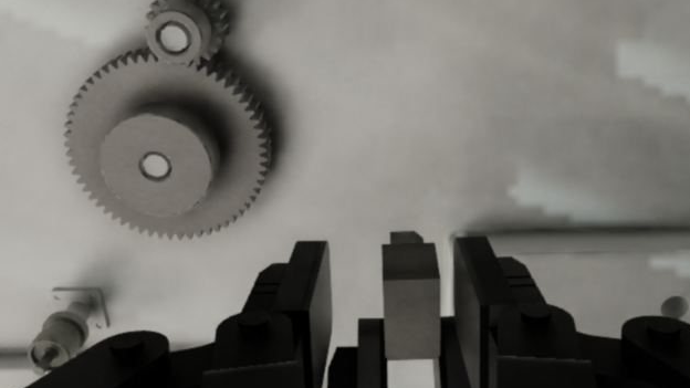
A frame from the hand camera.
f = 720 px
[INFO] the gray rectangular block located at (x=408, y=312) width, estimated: 12 millimetres
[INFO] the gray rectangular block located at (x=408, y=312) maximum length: 31 millimetres
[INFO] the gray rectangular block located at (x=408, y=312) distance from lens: 156 millimetres
